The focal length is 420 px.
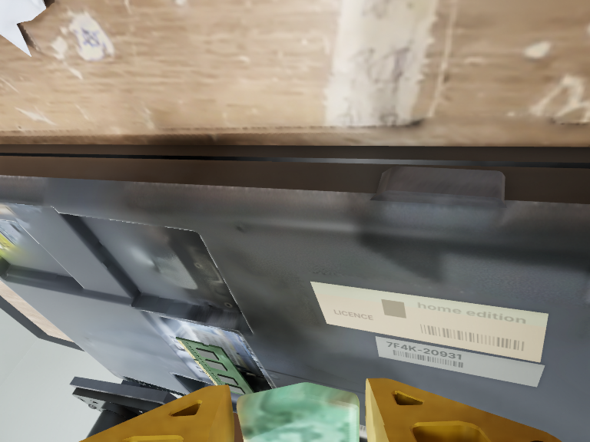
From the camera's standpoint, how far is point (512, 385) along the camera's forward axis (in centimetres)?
15.5

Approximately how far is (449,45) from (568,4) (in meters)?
0.025

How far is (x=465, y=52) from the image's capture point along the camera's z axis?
10.5cm

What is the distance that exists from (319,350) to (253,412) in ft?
0.336

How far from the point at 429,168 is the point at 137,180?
0.100m

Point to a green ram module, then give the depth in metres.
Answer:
(214, 366), 0.246 metres

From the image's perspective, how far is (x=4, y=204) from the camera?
0.192 metres

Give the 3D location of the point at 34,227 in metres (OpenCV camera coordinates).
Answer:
(-0.123, 0.003, 0.200)

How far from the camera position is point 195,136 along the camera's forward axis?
159mm

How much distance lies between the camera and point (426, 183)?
0.112 metres

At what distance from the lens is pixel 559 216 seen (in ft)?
0.328

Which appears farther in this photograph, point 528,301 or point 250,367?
point 250,367

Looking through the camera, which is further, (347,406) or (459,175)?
(459,175)

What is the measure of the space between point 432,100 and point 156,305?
6.78 inches

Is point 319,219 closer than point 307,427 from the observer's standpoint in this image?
No

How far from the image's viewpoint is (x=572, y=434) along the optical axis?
168 millimetres

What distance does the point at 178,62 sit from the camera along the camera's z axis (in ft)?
0.448

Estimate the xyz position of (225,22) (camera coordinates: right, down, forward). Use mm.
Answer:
(-20, -57, 121)
